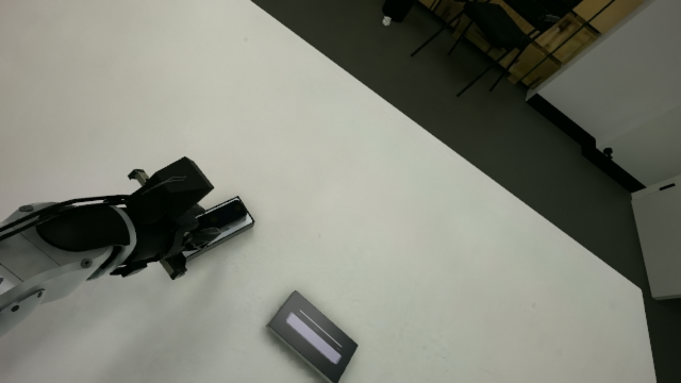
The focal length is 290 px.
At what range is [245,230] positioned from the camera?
41.5 cm

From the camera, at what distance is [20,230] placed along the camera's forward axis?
15.6cm

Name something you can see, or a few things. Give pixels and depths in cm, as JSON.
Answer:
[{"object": "black box lid", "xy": [327, 360], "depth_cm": 36.4}]

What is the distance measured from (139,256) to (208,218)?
12.7 centimetres

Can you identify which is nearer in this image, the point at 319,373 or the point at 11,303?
the point at 11,303

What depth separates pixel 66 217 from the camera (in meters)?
0.189

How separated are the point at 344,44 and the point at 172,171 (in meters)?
2.055

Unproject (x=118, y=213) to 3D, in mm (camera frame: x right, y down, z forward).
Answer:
(-170, 17, 224)

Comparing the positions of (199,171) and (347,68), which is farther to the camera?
(347,68)

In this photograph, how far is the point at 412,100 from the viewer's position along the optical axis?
203.3 cm

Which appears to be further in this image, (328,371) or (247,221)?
(247,221)

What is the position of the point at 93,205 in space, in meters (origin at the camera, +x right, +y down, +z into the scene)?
(-0.177, 0.010, 0.208)

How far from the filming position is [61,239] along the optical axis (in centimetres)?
18.1

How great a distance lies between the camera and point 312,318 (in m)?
0.379

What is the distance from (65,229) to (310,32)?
6.772ft

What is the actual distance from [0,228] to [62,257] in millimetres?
37

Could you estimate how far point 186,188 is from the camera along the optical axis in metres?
0.240

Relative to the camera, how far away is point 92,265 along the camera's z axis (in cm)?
19.3
